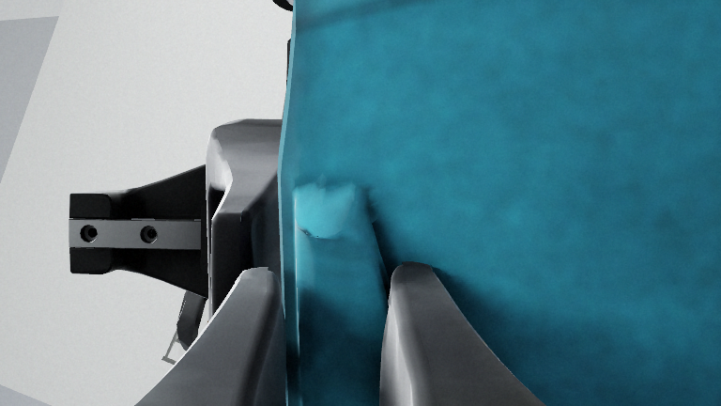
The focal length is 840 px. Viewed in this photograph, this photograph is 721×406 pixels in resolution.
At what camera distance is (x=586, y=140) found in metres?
0.107

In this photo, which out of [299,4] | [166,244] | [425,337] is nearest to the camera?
[425,337]

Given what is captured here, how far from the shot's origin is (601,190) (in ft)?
0.356

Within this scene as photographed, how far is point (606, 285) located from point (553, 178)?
16 mm

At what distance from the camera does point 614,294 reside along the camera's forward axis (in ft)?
0.367

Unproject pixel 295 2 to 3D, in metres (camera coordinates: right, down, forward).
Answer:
(-0.009, -0.027, 0.114)

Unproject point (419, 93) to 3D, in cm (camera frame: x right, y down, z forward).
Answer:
(0.8, -1.4, 11.1)

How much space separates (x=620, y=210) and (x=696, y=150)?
0.012 meters

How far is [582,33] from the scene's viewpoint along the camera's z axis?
4.08 inches

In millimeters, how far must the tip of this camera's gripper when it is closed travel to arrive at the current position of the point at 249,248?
17

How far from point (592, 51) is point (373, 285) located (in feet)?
0.136

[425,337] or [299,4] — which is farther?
[299,4]

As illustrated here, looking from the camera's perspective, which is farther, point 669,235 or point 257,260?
point 257,260

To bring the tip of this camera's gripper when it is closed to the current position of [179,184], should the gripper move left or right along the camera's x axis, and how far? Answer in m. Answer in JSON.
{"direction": "left", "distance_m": 0.042}

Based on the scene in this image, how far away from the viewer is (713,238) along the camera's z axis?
4.18 inches

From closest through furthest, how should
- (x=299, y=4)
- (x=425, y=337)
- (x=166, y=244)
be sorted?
(x=425, y=337), (x=299, y=4), (x=166, y=244)

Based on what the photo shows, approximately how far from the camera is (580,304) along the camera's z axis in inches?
4.47

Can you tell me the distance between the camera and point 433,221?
0.116 m

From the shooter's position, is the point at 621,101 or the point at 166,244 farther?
the point at 166,244

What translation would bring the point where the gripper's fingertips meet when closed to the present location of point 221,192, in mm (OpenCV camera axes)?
(-28, -20, 68)

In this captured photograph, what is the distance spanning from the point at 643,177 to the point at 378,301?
0.125 ft

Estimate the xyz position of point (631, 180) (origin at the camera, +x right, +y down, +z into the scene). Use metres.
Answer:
(0.034, -0.003, 0.107)

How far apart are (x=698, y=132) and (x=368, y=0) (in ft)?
0.146

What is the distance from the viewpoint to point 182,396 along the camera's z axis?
0.272 feet

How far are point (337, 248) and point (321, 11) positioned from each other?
0.032 meters

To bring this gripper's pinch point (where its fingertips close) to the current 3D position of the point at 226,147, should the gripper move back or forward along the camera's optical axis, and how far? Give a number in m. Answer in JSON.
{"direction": "forward", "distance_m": 0.056}

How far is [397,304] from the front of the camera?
104mm
